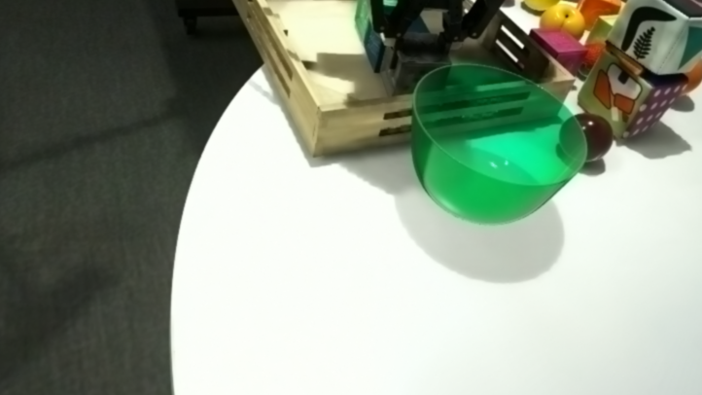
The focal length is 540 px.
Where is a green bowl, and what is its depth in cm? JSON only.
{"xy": [524, 153], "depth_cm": 52.0}
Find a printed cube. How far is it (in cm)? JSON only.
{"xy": [682, 27], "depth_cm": 54.4}
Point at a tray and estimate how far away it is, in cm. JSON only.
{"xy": [300, 39], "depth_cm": 61.7}
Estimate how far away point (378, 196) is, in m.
0.466
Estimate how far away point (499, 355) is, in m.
0.378
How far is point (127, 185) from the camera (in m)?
1.312
